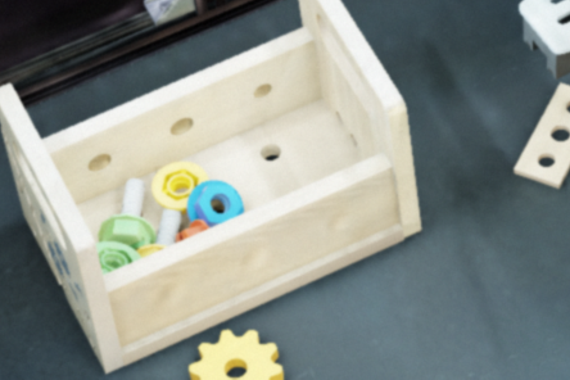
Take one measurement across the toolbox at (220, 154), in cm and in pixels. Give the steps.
Actual size ≈ 22.8 cm
Endpoints: (36, 238), (390, 78)
Apparent size = √((390 - 36)² + (238 - 78)²) = 388 px
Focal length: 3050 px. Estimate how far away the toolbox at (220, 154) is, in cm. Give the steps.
Distance = focal length × actual size / apparent size = 3050 × 22.8 / 388 = 179.2 cm
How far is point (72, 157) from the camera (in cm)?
179.2
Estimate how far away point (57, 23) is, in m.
1.887
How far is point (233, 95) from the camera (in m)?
1.821
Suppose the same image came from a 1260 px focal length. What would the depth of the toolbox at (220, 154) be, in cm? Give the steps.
Distance = focal length × actual size / apparent size = 1260 × 22.8 / 388 = 74.0 cm
